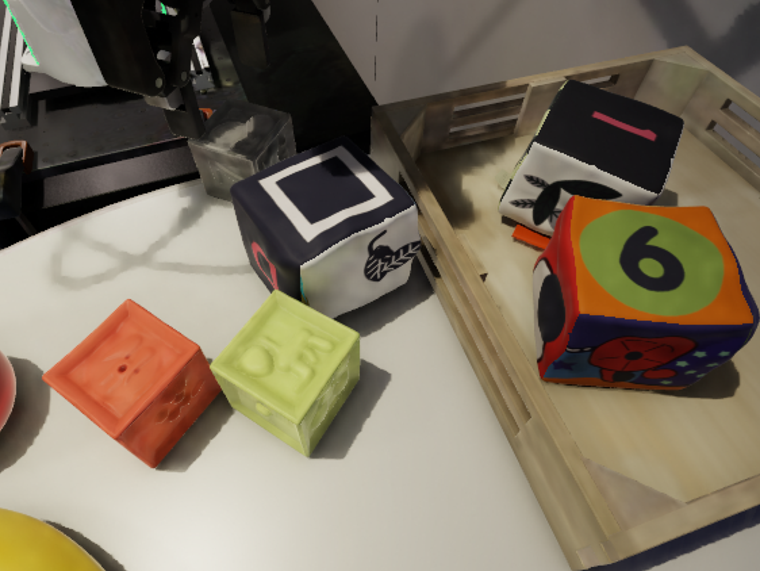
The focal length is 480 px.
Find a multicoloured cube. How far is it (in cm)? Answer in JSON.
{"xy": [603, 313], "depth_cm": 21.5}
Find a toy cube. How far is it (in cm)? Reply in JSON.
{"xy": [595, 121], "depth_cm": 28.7}
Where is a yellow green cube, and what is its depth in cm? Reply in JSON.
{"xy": [279, 379], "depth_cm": 22.7}
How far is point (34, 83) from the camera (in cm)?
52.1
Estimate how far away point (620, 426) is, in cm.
25.8
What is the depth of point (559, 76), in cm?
37.4
